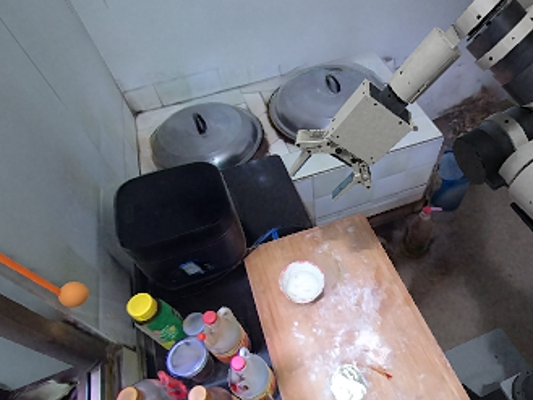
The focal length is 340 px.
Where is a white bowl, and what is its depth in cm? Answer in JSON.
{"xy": [311, 282], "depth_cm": 90.1}
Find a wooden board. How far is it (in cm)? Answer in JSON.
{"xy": [378, 323], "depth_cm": 85.7}
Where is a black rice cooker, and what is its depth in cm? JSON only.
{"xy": [175, 248], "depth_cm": 82.5}
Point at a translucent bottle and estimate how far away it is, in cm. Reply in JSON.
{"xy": [256, 373], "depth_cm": 68.0}
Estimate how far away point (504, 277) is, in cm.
178.1
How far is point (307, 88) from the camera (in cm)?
144.9
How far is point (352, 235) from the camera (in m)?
1.018
